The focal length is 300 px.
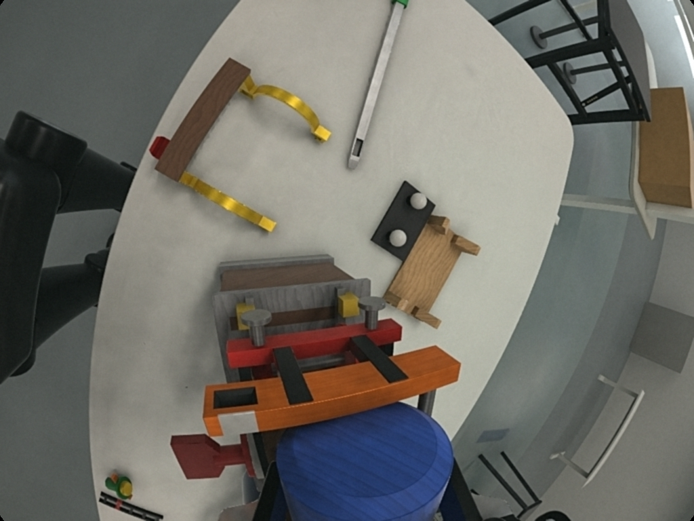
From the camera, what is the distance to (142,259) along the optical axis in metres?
0.247

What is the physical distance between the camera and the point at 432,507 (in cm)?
7.2

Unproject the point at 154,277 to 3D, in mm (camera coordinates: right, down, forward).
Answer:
(-193, 17, 255)

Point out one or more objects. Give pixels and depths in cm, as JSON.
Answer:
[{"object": "black table", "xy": [619, 115], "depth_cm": 66.7}, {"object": "toy train component", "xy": [202, 456], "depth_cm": 15.8}, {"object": "long thin bar", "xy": [364, 126], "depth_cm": 29.3}, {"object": "cradle", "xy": [434, 234], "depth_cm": 35.3}, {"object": "straps", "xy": [169, 161], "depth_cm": 20.5}]

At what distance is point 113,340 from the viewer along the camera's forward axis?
0.806ft

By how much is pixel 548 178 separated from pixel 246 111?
0.492 meters

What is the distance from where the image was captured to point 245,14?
227mm

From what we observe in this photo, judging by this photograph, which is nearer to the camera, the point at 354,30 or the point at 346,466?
the point at 346,466

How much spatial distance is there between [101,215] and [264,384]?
3.564 ft

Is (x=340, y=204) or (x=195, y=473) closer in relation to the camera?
(x=195, y=473)

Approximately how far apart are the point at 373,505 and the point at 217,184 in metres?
0.277

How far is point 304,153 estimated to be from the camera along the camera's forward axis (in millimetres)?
285

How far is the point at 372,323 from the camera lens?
153 mm

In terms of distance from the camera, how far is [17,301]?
0.576ft

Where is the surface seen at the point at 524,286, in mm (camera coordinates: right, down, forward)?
(309, 46, 453)

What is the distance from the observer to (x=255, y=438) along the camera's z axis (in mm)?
140

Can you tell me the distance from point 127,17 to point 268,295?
1297mm

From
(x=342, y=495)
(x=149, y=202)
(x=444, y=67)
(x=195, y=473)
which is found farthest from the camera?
(x=444, y=67)
